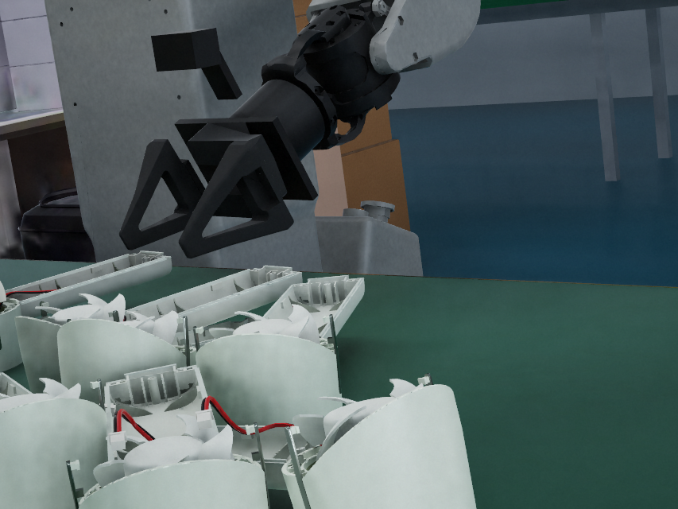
Q: Does the camera see pixel 57,496 from a shorter distance than pixel 95,324?
A: Yes.
Q: whether pixel 1,386 is farther from the viewer than pixel 389,93
A: No.
Q: Pixel 417,26 is how far from the camera?
A: 104.6cm.
Q: closer one? pixel 56,474 / pixel 462,316
A: Pixel 56,474.
Q: Calculate the distance from pixel 417,26 to pixel 389,93.
A: 5.7cm.
